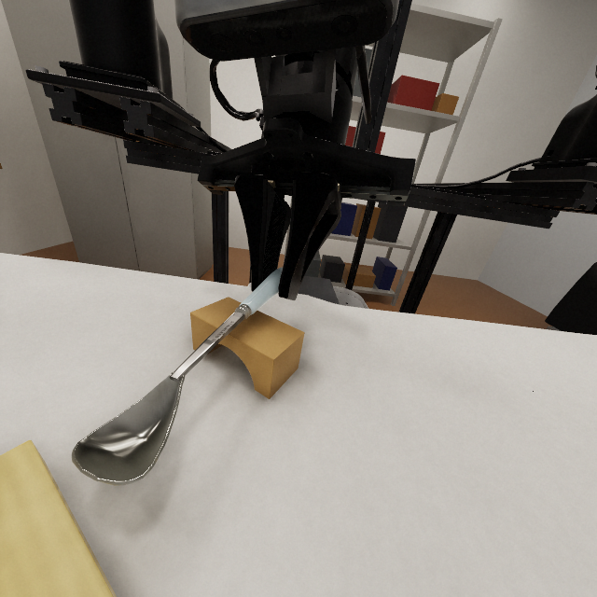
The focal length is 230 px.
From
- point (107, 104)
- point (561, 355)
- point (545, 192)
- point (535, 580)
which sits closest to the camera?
point (535, 580)

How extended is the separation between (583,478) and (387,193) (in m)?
0.17

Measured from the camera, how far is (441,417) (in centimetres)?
12.0

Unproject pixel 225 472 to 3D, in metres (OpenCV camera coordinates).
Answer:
(-0.027, 0.065, 0.084)

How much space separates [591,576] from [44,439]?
0.637ft

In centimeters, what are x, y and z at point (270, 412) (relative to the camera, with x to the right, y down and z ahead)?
(-1.4, 5.5, 10.9)

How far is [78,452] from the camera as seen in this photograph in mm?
62

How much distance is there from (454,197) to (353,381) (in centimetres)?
39.9

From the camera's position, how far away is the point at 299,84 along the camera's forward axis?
11.8 cm

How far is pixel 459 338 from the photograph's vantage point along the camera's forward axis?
0.20 metres

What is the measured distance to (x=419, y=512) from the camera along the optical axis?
82 mm

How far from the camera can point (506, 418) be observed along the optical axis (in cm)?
12.6

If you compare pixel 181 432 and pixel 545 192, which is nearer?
pixel 181 432

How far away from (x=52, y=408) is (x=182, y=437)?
5.8 centimetres

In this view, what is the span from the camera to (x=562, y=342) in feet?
0.71

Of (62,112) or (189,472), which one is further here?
(62,112)

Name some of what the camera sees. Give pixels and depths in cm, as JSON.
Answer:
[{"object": "spoon", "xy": [126, 437], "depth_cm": 7.1}]

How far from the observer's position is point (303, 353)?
0.495 feet
